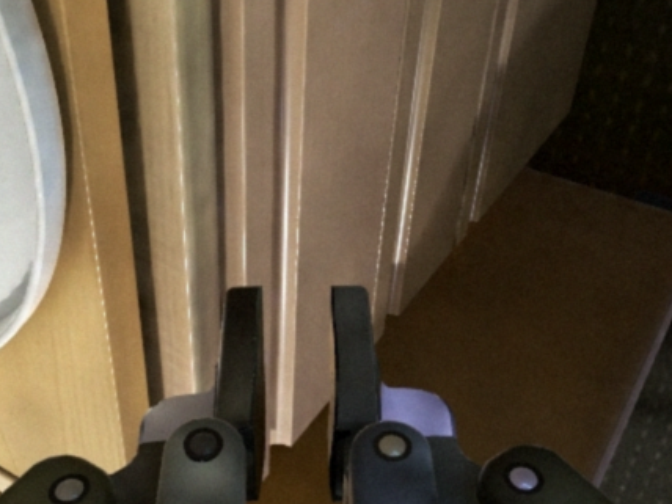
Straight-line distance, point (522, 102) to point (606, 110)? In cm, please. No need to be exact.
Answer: Around 30 centimetres, point to point.
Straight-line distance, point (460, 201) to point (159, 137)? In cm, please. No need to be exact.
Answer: Around 36 centimetres, point to point.
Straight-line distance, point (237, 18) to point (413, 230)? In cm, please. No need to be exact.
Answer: Around 26 centimetres, point to point.
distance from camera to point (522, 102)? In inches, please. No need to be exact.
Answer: Estimated at 26 inches.
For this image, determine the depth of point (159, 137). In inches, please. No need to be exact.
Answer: The depth is 11 inches.
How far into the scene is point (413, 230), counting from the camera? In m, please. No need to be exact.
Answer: 0.52 metres from the camera.
